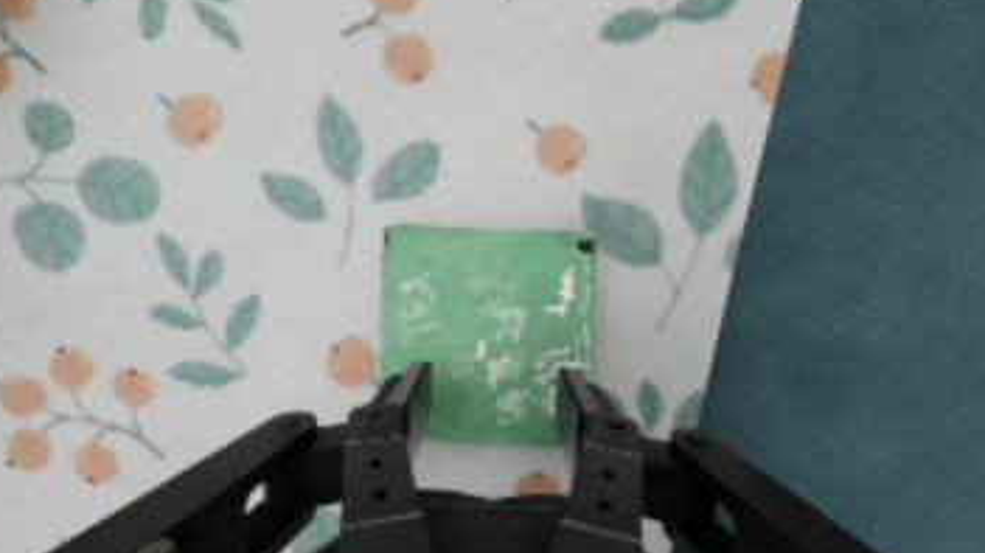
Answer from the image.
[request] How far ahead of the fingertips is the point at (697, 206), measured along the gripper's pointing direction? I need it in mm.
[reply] Still 40 millimeters.
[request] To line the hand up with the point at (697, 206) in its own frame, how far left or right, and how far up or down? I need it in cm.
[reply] Go 8.7 centimeters right and 6.7 centimeters up.
